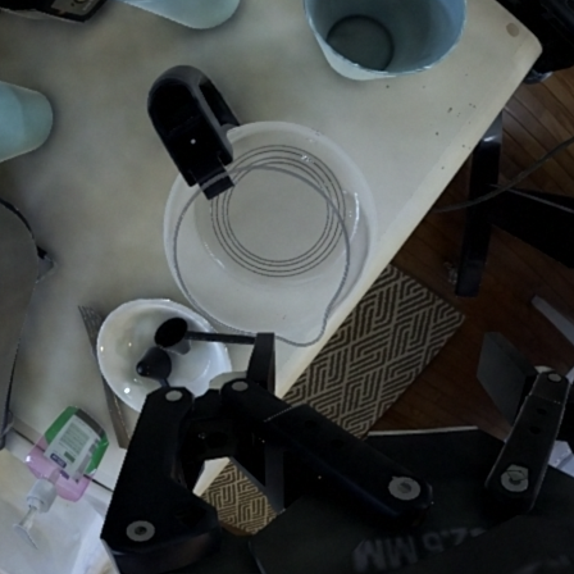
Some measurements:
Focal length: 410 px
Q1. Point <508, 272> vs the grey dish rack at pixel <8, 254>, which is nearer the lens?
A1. The grey dish rack at pixel <8, 254>

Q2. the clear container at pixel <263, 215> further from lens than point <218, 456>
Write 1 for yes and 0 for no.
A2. 1

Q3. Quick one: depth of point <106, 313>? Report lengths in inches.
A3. 15.5 in

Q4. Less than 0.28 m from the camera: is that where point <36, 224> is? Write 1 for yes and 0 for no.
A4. 0

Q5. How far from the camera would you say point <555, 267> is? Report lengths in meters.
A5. 1.261 m

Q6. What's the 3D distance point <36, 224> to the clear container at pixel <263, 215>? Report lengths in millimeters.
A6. 235 mm

